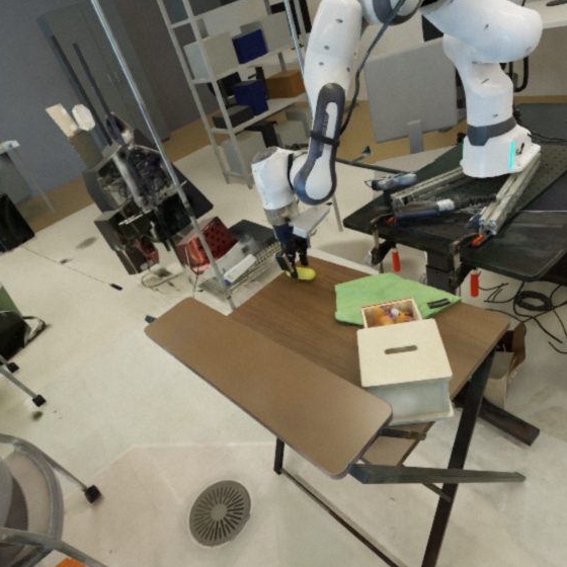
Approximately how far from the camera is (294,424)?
27.03 inches

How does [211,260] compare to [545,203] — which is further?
[211,260]

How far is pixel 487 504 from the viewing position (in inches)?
49.86

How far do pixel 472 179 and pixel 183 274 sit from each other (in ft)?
6.919

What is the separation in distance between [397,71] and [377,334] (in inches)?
69.48

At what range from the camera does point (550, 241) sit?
3.322ft

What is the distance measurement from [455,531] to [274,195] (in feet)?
3.578

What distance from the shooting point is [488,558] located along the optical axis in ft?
3.793

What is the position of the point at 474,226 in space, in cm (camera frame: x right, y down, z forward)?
(49.3, -14.7, 111.6)

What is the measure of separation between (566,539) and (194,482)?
1203mm

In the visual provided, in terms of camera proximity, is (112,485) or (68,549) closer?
(68,549)

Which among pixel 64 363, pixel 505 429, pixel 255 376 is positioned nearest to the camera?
pixel 255 376

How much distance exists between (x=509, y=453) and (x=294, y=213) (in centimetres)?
104.9

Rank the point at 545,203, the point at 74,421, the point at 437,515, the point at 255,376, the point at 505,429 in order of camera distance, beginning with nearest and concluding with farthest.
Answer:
the point at 255,376
the point at 437,515
the point at 545,203
the point at 505,429
the point at 74,421

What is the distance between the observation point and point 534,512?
121.6cm

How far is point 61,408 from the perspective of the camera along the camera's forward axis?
86.16 inches

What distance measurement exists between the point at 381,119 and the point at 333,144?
1.482 meters

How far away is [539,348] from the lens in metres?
1.667

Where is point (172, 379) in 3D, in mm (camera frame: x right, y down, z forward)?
(-558, 482, 2129)

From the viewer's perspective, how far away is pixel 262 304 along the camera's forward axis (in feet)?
3.940

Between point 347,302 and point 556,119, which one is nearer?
point 347,302

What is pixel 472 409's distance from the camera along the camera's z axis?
37.13 inches

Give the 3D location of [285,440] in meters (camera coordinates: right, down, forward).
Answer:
(0.002, 0.251, 0.671)
